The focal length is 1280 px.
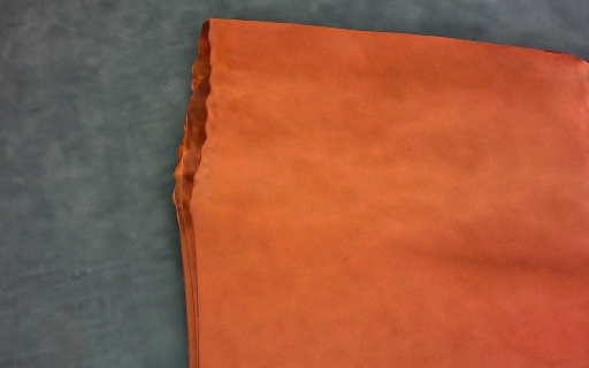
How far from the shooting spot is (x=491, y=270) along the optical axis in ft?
1.412

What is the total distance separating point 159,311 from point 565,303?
0.450 feet

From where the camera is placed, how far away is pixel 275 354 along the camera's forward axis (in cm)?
41.6

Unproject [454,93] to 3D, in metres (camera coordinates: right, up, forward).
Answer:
(0.060, 0.034, 0.474)

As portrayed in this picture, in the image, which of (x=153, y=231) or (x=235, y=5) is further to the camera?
(x=235, y=5)

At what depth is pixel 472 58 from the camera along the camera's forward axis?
48.1 cm

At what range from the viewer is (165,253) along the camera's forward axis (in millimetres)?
453

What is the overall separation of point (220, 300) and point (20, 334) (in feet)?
0.233

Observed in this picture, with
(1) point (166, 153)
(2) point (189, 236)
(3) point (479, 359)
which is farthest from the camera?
(1) point (166, 153)

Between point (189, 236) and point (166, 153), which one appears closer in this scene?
point (189, 236)

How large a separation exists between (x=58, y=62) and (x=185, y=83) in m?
0.054

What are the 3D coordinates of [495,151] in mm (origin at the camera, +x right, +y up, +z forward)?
(72, 12, 457)

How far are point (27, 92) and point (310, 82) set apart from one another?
4.46 inches

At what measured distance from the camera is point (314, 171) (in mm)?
455

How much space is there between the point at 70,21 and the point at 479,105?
173mm

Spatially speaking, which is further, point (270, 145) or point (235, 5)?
point (235, 5)

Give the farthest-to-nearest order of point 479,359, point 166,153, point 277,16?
point 277,16
point 166,153
point 479,359

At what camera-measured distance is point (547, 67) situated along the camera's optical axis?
1.561ft

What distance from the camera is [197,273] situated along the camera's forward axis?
43.4 centimetres

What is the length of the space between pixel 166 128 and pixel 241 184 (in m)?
0.053

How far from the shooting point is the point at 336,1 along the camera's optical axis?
51.9 centimetres

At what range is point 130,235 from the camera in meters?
0.459

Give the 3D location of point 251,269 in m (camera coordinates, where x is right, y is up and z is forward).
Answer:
(-0.015, -0.029, 0.433)
